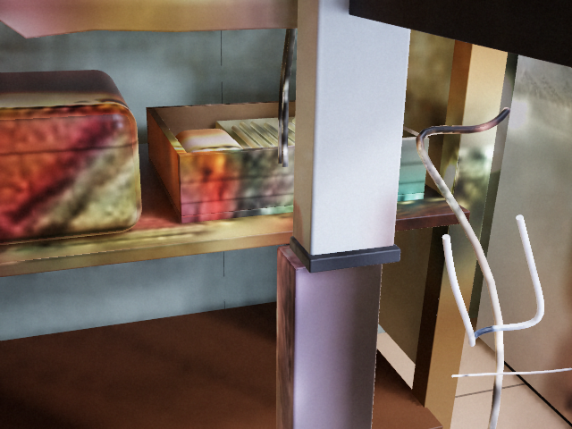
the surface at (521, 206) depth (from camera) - 1.37 m
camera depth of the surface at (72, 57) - 1.17 m
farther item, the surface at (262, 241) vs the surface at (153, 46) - the surface at (153, 46)
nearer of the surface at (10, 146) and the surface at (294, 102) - the surface at (10, 146)
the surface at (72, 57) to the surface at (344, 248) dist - 0.74 m
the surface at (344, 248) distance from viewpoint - 0.64 m
